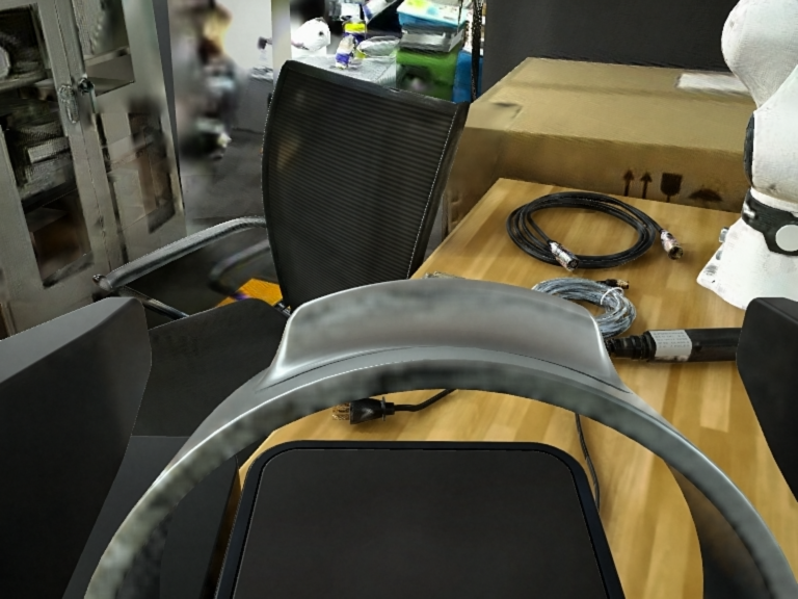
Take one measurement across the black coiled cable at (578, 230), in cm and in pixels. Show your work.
Actual span ≈ 24.6 cm
Edges: (509, 235), (658, 225)
Span in pixels = √((658 - 509)² + (235 - 225)²) = 149 px
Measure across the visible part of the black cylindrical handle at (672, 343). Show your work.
Actual span ≈ 3.9 cm
Edges: (672, 329), (673, 362)
Span in pixels = √((673 - 672)² + (362 - 329)²) = 33 px
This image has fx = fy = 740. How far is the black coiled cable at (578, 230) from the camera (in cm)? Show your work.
Distance from the camera = focal length · actual span / span in pixels = 740 · 24.6 / 149 = 122.2 cm
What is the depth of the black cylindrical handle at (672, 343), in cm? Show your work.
Distance from the camera = focal length · actual span / span in pixels = 740 · 3.9 / 33 = 87.5 cm
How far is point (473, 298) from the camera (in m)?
0.122
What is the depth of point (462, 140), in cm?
146.5
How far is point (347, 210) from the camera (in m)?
1.243
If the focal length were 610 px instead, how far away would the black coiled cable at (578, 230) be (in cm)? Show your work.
Distance from the camera = focal length · actual span / span in pixels = 610 · 24.6 / 149 = 100.7 cm
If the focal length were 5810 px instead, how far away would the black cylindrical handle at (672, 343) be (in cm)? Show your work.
Distance from the camera = focal length · actual span / span in pixels = 5810 · 3.9 / 33 = 686.6 cm
